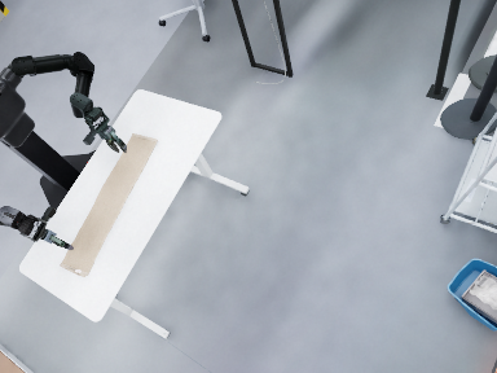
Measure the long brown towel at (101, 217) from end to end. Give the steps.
Physical size ~ 79.6 cm
Opposite edges: (72, 272), (146, 136)
Apparent size = sqrt((146 - 72)**2 + (272 - 136)**2) = 155 px
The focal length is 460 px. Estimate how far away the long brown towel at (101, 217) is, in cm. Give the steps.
Depth = focal length * physical size / apparent size = 460 * 79.6 / 155 = 236.2 cm
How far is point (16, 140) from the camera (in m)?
2.38
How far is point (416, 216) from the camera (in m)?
2.57
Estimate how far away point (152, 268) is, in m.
2.97
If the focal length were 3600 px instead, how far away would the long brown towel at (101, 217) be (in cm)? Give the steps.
Depth = focal length * physical size / apparent size = 3600 * 79.6 / 155 = 1848.8 cm
